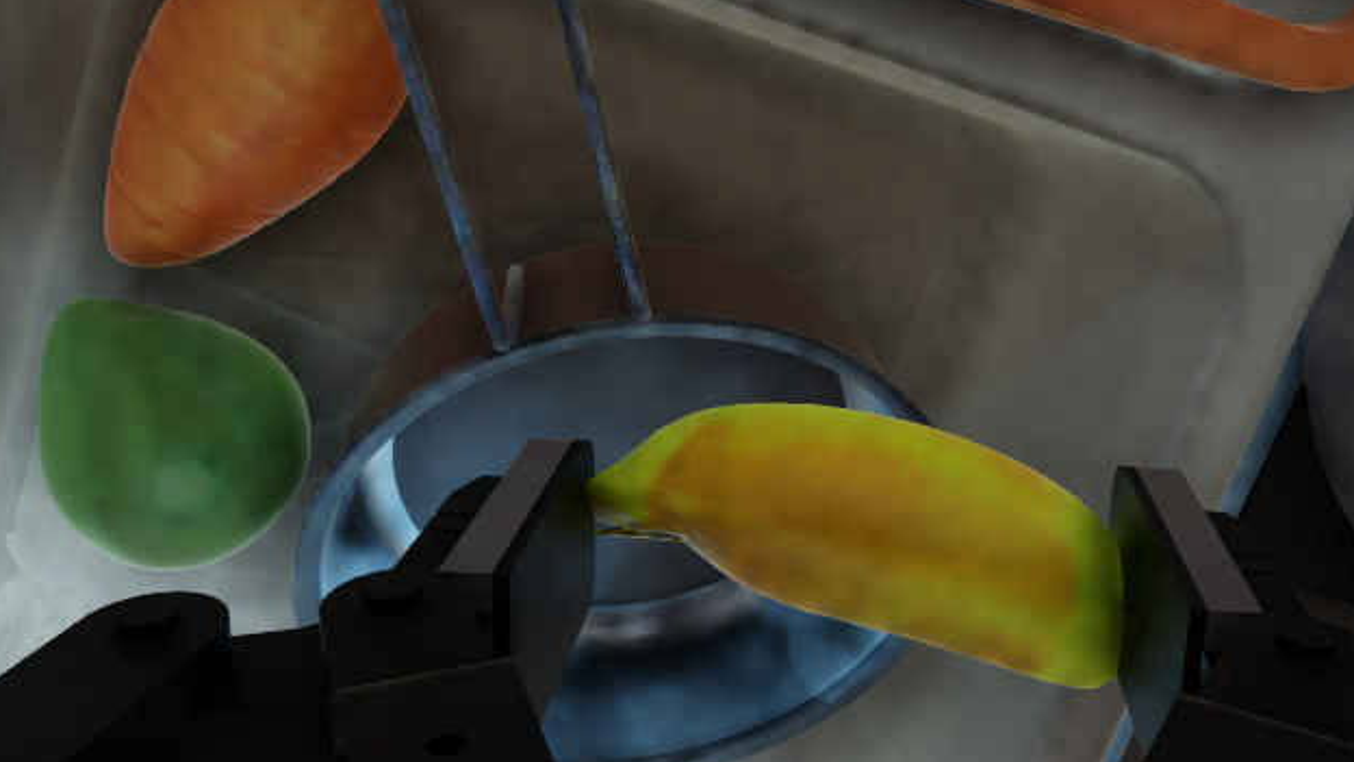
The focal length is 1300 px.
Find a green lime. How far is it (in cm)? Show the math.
Location: (135, 467)
Edges: (143, 568), (193, 315)
Apparent size = √((193 − 143)² + (568 − 315)²) = 258 px
Physical size ≈ 3.6 cm
Depth = focal length × physical size ÷ apparent size = 1300 × 3.6 ÷ 258 = 18.1 cm
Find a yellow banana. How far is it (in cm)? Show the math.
Location: (1057, 595)
Edges: (634, 450), (1123, 594)
Apparent size = √((1123 − 634)² + (594 − 450)²) = 510 px
Physical size ≈ 5.6 cm
Depth = focal length × physical size ÷ apparent size = 1300 × 5.6 ÷ 510 = 14.3 cm
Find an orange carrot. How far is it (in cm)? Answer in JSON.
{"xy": [270, 111], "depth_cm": 17.2}
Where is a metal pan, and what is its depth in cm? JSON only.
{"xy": [511, 335], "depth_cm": 16.8}
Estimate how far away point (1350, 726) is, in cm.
9.8
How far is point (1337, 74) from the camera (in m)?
0.16
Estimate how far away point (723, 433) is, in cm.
13.9
